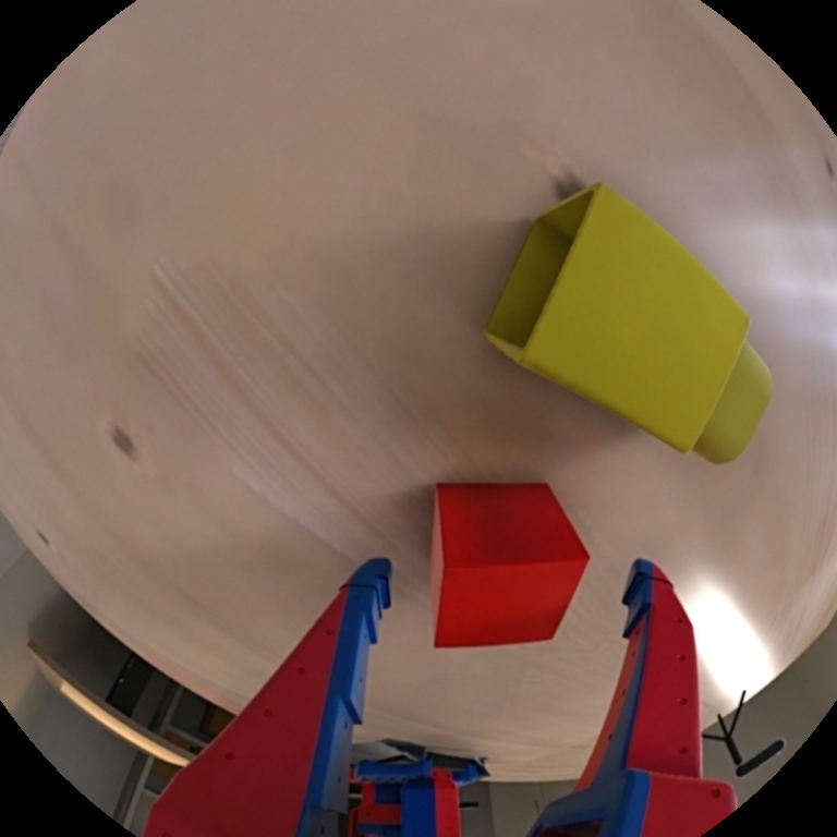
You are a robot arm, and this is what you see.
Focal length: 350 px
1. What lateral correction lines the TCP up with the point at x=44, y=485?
Probably 18.8 cm to the left.
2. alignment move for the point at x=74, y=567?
Just 20.4 cm to the left and 5.9 cm down.
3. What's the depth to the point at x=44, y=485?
Its depth is about 9.5 cm.
